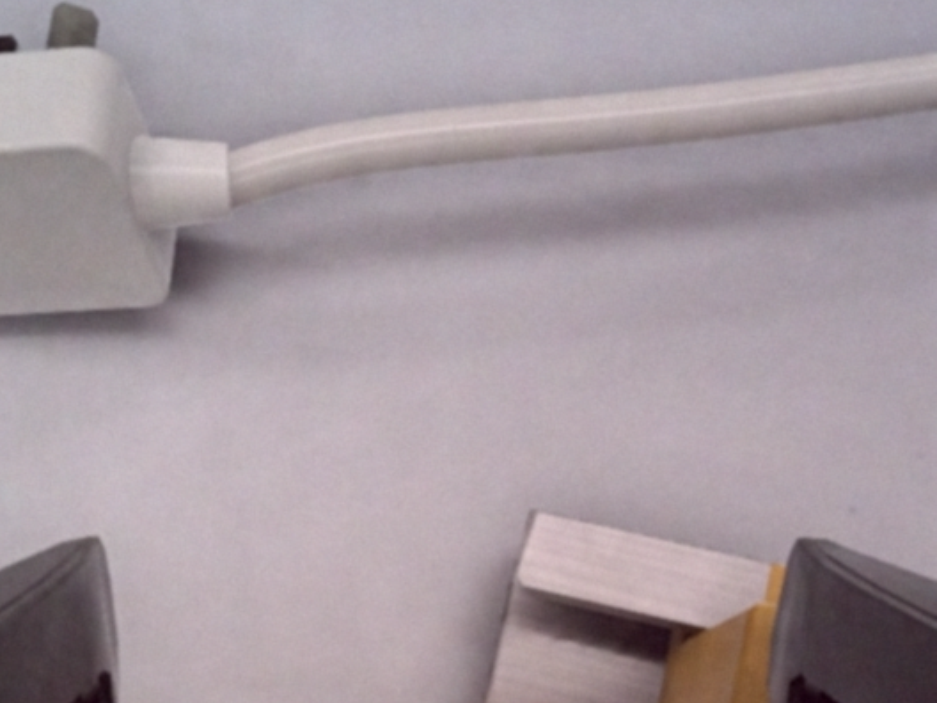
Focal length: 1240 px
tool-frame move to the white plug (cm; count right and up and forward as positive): (-5, 2, 7)
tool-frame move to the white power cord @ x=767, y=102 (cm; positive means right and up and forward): (5, 2, 8)
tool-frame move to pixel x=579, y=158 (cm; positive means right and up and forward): (3, 1, 10)
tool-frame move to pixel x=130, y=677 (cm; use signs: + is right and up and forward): (-4, -5, 5)
